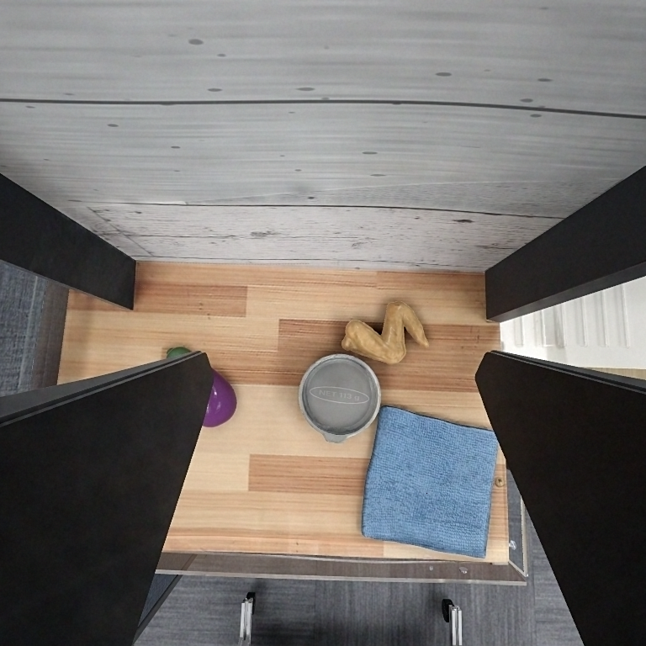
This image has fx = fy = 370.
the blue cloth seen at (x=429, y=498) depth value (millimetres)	313
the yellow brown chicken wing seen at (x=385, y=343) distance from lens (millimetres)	322
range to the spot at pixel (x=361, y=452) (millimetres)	326
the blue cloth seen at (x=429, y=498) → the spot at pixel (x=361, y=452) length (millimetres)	67
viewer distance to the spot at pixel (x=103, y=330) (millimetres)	342
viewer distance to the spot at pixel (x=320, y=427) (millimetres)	304
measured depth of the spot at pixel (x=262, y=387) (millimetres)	335
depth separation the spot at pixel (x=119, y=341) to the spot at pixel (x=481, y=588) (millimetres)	518
